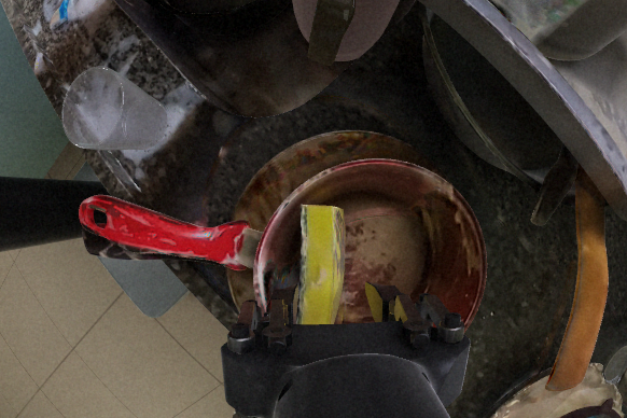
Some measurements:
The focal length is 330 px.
Give the two-axis move, ignoring depth, that centers the gripper on the translucent drinking cup at pixel x=107, y=119. Use centimetres.
left: 21.4 centimetres, up: 13.5 centimetres

The spot at pixel x=439, y=244, the spot at pixel x=475, y=65: which is nearer to the fingertips?
the spot at pixel x=439, y=244

aim check on the spot at pixel x=351, y=314, tolerance 3 centimetres
no

